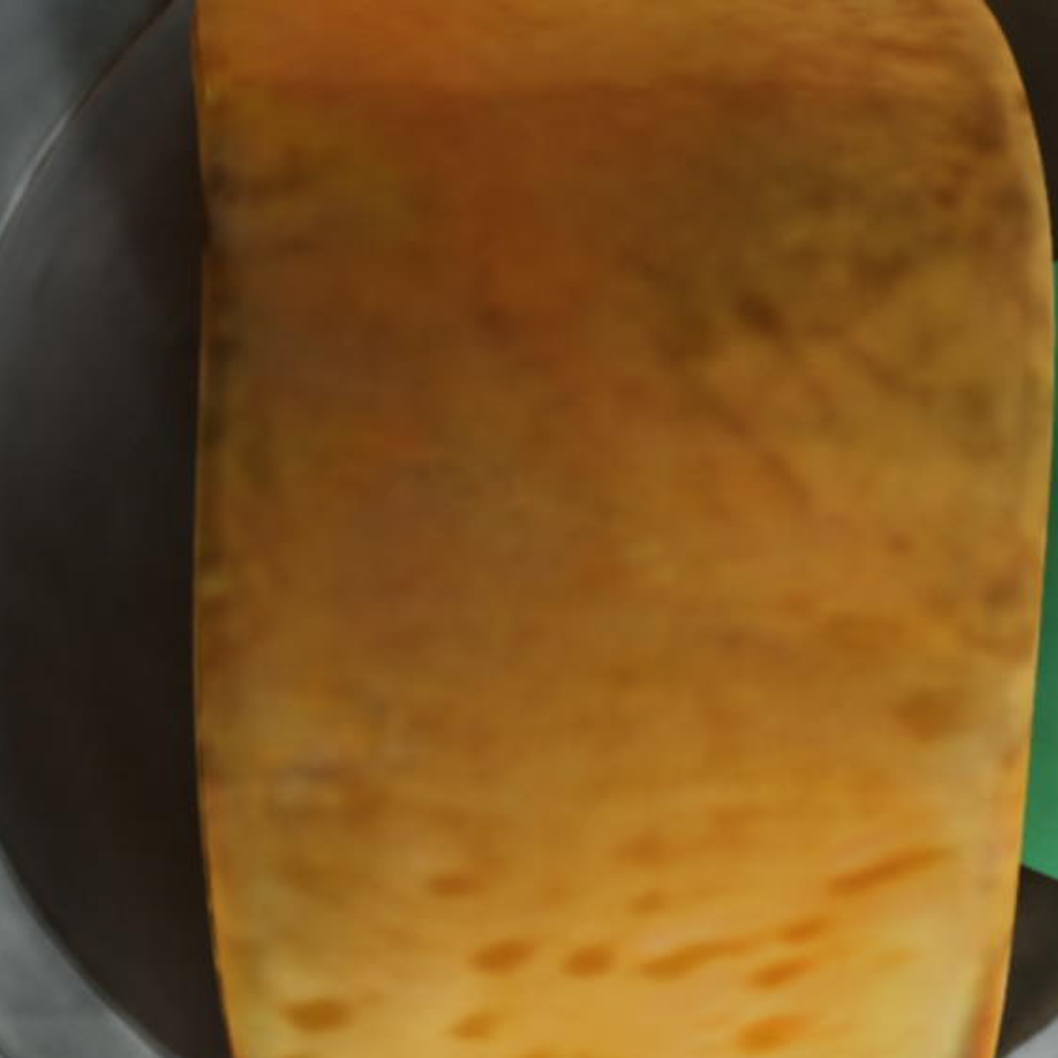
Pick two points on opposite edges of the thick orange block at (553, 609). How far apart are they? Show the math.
Physical span ≈ 5.7 cm
Opposite edges: (194, 612), (1040, 607)
Apparent span = √((1040 − 194)² + (612 − 607)²) = 846 px
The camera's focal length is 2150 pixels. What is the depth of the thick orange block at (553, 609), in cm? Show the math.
Distance = focal length × physical span ÷ apparent span = 2150 × 5.7 ÷ 846 = 14.5 cm
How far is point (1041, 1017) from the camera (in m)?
0.245
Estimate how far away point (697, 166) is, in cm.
14.8
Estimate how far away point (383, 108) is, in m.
0.149
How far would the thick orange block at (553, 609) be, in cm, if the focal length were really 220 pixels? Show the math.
Distance = focal length × physical span ÷ apparent span = 220 × 5.7 ÷ 846 = 1.5 cm
